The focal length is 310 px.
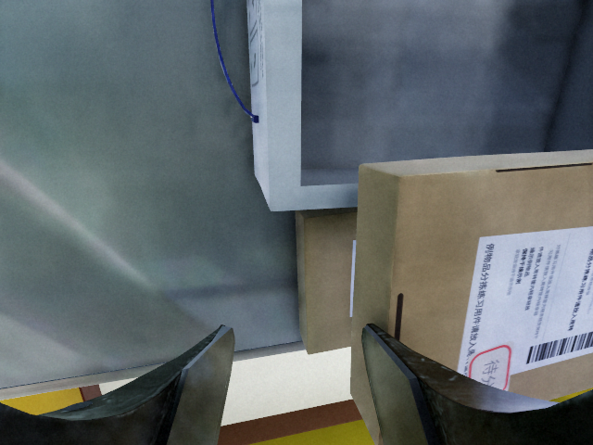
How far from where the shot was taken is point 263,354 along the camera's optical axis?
0.31m

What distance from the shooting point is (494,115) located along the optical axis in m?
0.27

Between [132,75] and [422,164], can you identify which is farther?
[132,75]

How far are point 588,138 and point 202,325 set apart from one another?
14.15 inches

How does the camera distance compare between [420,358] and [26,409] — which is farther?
[26,409]

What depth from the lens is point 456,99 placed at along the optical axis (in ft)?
0.83

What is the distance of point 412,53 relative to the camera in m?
0.23

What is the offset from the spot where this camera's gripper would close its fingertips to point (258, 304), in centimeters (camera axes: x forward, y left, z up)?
(14.6, 3.5, -3.0)

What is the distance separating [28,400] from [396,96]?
1610mm

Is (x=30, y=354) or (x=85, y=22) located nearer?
(x=85, y=22)

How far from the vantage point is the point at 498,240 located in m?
0.12

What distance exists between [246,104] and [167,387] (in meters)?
0.19

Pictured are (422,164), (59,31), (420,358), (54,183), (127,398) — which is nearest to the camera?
(127,398)

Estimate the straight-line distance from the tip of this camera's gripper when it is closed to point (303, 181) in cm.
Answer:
10.1

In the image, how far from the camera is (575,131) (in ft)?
0.86

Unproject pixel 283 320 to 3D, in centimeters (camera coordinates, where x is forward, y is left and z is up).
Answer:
(29.6, 1.2, -9.3)

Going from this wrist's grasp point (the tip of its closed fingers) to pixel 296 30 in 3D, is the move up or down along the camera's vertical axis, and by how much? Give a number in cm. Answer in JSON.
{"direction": "up", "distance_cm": 12.6}

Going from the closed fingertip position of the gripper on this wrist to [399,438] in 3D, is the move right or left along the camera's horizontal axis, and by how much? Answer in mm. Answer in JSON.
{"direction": "right", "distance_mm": 31}

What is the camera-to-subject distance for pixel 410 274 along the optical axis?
119mm

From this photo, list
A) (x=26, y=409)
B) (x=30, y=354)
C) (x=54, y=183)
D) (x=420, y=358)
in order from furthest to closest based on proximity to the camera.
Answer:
(x=26, y=409)
(x=30, y=354)
(x=54, y=183)
(x=420, y=358)

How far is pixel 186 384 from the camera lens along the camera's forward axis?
85mm

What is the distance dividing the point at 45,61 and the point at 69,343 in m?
0.21

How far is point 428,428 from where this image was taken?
7.3 cm

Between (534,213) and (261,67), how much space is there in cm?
13.8

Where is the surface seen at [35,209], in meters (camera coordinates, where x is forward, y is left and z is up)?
(0.217, 0.181, 0.009)

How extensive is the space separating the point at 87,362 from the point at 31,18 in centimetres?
25.4

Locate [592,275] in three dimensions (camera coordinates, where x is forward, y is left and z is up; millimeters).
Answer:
(145, -138, -25)
